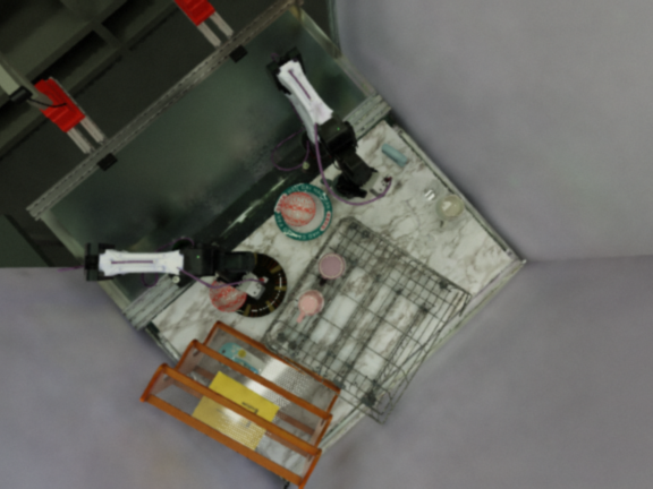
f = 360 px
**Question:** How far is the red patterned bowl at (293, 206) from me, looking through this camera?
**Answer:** around 1.28 meters

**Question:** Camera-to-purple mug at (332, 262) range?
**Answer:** around 1.17 meters

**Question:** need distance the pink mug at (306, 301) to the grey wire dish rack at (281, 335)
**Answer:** around 0.20 meters

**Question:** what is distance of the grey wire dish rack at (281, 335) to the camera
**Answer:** around 1.25 meters

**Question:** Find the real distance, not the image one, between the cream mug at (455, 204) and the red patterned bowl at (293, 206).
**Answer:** around 0.58 meters

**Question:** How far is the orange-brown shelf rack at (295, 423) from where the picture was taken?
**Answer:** around 1.11 meters

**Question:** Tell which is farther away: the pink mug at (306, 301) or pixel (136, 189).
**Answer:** pixel (136, 189)

